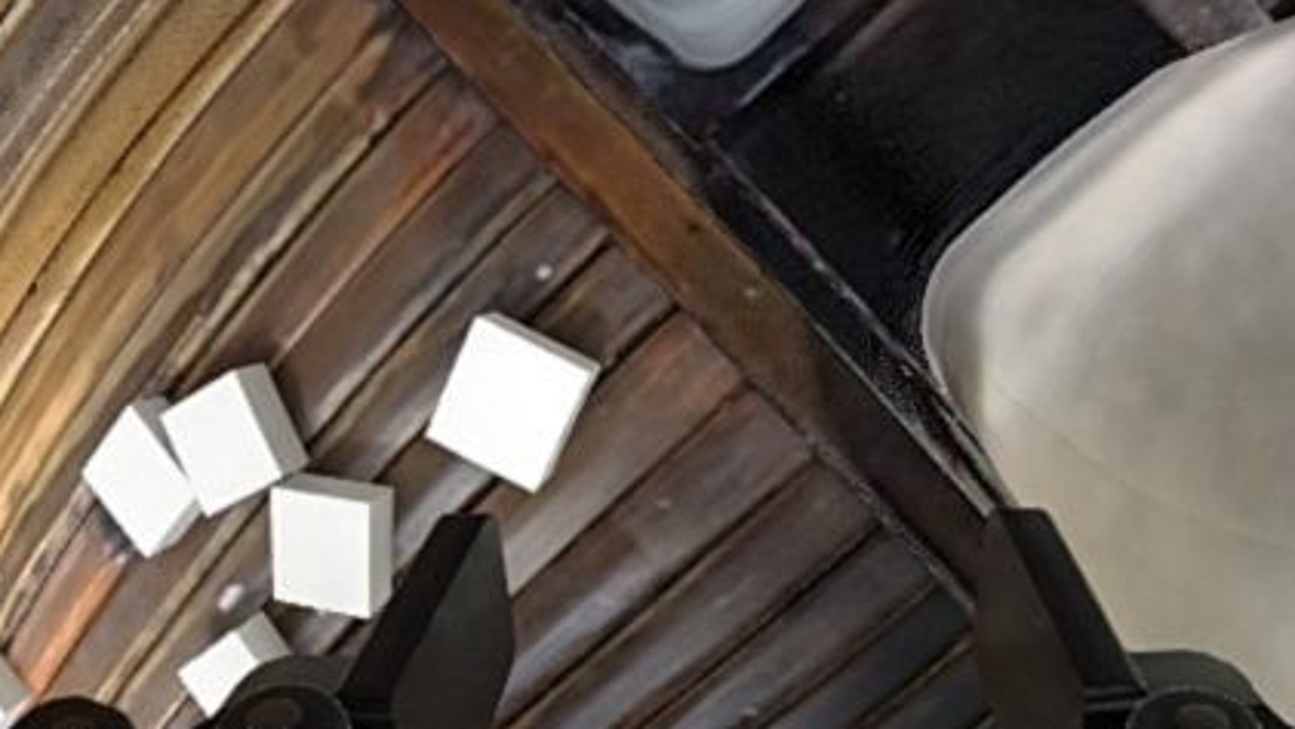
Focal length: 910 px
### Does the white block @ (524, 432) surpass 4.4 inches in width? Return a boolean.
false

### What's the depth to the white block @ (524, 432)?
12.6 inches

